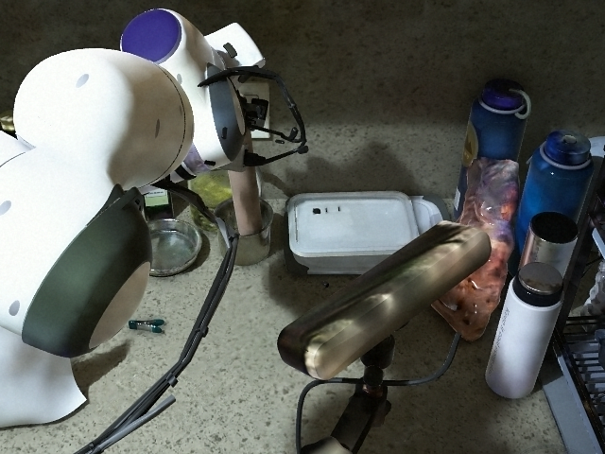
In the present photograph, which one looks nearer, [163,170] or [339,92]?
[163,170]

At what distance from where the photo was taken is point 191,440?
109.8cm

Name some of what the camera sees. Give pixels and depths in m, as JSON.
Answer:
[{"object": "dish rack", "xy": [574, 274], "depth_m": 1.075}, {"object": "white lidded food container", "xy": [310, 235], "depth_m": 1.401}, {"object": "white tumbler", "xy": [543, 281], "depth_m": 1.025}, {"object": "empty cardboard tube", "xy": [244, 213], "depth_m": 1.272}, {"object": "dark blue water bottle", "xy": [491, 109], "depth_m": 1.265}, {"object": "plastic container", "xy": [333, 266], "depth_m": 1.348}]

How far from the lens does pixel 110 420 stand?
112.1 cm

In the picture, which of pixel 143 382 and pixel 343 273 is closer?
pixel 143 382

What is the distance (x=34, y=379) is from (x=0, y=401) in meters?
0.05

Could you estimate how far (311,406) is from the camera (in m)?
1.14

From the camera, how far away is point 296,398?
3.780ft

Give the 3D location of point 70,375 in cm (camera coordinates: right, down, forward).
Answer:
(-33.2, 21.2, 111.8)

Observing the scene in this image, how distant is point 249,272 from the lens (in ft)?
4.41

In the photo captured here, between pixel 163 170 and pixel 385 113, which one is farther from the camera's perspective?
pixel 385 113

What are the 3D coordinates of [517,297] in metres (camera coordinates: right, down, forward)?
(0.286, 0.094, 1.039)

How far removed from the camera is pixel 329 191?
4.864 ft

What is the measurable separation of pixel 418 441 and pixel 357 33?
25.24 inches

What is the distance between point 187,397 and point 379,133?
574 mm

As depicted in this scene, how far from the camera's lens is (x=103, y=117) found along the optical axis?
0.52 meters

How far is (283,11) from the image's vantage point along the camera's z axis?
123.8 centimetres

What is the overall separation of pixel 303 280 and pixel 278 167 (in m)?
0.23
